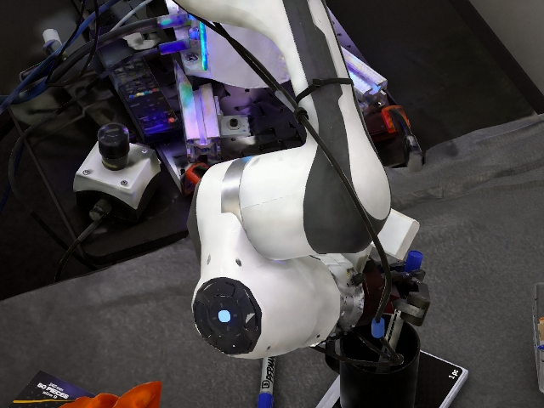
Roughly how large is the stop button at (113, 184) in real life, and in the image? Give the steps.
Physical size ≈ 10.6 cm
Opposite edges: (95, 220), (135, 144)
Size in the image = √((135 - 95)² + (220 - 144)²) = 86 px
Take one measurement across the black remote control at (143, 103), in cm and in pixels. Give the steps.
Physical size ≈ 5.0 cm
Opposite edges: (128, 112), (163, 93)
Size in the image = √((163 - 128)² + (112 - 93)²) = 40 px
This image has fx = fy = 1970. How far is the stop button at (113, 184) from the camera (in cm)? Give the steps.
Distance from the camera = focal length · physical size / size in the image = 1970 · 10.6 / 86 = 242.8 cm
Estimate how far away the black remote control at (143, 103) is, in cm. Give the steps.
Distance from the camera = focal length · physical size / size in the image = 1970 · 5.0 / 40 = 246.2 cm
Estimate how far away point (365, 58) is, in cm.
253.4
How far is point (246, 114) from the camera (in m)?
2.44
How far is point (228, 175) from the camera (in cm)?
174.1
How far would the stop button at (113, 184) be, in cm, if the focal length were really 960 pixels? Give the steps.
Distance from the camera = focal length · physical size / size in the image = 960 · 10.6 / 86 = 118.3 cm
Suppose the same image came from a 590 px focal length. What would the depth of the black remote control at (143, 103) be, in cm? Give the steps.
Distance from the camera = focal length · physical size / size in the image = 590 · 5.0 / 40 = 73.8 cm
